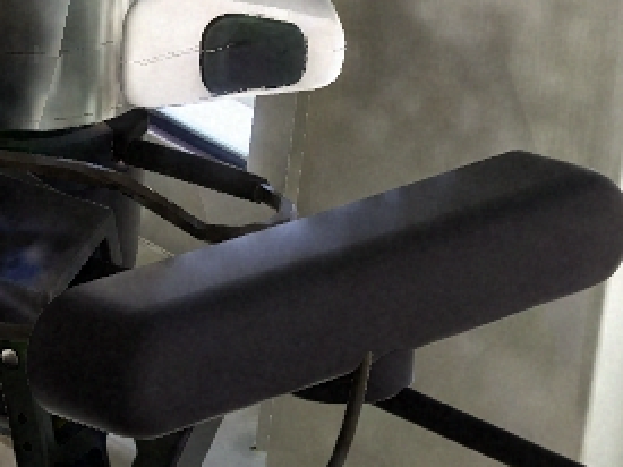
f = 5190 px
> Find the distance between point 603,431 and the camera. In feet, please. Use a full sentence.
Point 603,431 sits 5 ft from the camera.
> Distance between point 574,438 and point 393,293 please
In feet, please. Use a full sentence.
The distance of point 574,438 from point 393,293 is about 1 ft.
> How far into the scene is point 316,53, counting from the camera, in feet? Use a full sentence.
The camera is separated from point 316,53 by 5 ft.
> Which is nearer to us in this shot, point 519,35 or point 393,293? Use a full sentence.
Of point 519,35 and point 393,293, the lower depth value goes to point 393,293.
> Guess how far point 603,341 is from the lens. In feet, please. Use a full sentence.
Measured from the camera, point 603,341 is 5 ft away.
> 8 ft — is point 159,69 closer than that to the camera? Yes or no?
Yes
